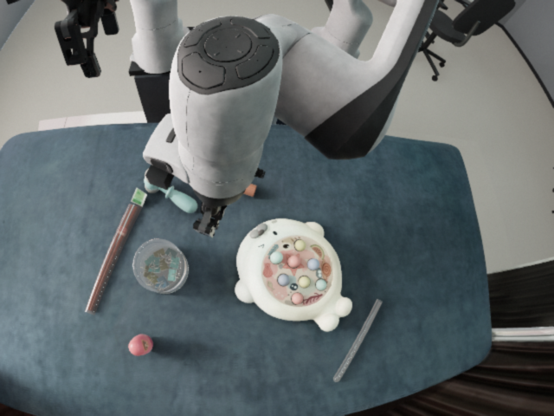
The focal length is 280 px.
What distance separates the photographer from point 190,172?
0.265m

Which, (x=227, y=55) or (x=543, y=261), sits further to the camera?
(x=543, y=261)

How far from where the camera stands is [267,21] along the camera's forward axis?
8.28 inches

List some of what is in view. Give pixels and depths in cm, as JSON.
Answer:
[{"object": "red brown chopsticks", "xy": [135, 210], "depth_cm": 53.8}, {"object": "clear plastic stick", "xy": [367, 322], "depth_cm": 55.7}, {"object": "clear round box", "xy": [162, 256], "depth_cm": 46.8}, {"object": "white bear toy", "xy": [305, 273], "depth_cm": 53.1}]

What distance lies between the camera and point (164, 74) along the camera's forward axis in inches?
26.54

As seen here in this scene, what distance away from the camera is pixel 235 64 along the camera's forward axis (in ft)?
0.519

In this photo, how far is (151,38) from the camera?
555 mm

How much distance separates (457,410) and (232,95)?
83.1 cm

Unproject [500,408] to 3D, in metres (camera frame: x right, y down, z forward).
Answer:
(0.519, 0.464, 0.385)

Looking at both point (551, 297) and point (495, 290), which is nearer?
point (551, 297)

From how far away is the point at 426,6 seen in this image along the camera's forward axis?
7.03 inches

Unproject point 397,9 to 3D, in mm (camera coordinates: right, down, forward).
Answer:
(108, -178, 192)

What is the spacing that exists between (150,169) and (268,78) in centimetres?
20.3

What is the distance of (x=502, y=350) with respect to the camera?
1.835ft

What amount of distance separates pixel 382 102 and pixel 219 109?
0.442 ft

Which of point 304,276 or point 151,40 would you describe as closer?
point 304,276

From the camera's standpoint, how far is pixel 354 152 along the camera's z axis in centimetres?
24.8

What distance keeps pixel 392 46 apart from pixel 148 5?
0.555 m
